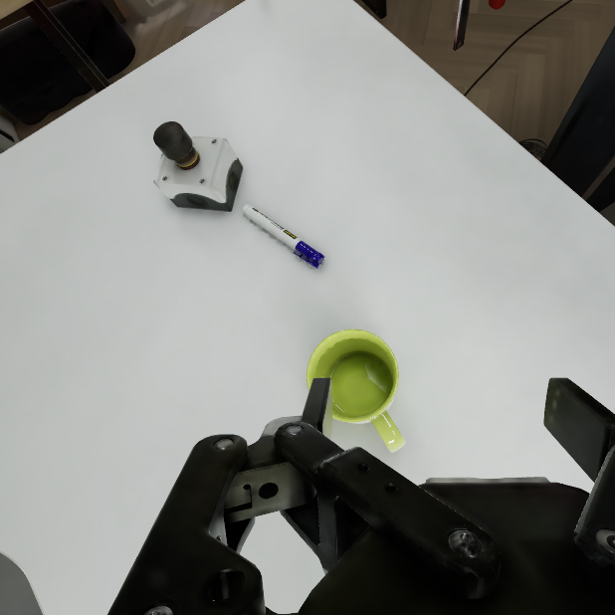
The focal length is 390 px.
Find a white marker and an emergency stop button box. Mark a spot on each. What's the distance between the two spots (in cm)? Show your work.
White marker: pixel (248, 209), depth ≈ 50.3 cm
Emergency stop button box: pixel (216, 176), depth ≈ 47.3 cm
Gap across the image ≈ 4.3 cm
Depth gap = 50.3 − 47.3 = 3.0 cm
Distance = √(gap across the image² + depth gap²) = √(4.3² + 3.0²) = 5.2 cm
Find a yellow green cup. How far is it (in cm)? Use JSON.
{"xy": [353, 376], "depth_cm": 44.1}
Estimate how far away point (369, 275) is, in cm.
48.1
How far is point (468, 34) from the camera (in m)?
1.504
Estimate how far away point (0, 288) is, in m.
0.516
